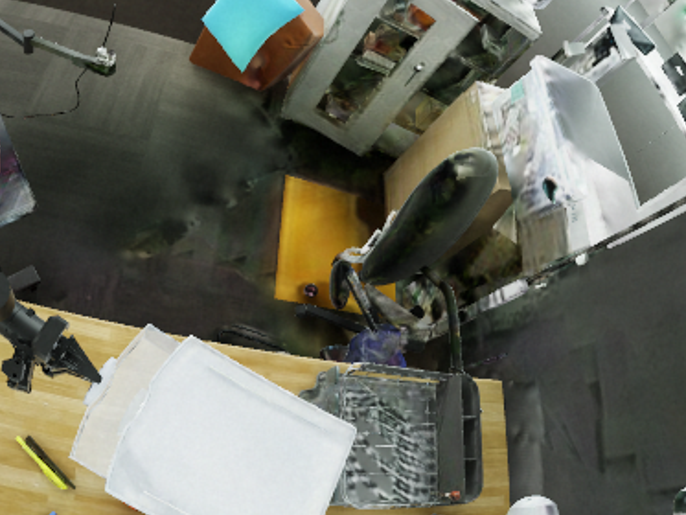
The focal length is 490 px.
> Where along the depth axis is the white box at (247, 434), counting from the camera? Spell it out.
Sixty-nine centimetres.
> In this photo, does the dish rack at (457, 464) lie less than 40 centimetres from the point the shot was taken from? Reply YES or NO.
NO.
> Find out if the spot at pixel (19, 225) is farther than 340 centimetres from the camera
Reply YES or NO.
NO.
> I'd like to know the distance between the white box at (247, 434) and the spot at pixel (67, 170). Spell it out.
One hundred sixty-one centimetres.
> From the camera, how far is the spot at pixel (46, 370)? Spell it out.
Sixty-four centimetres.
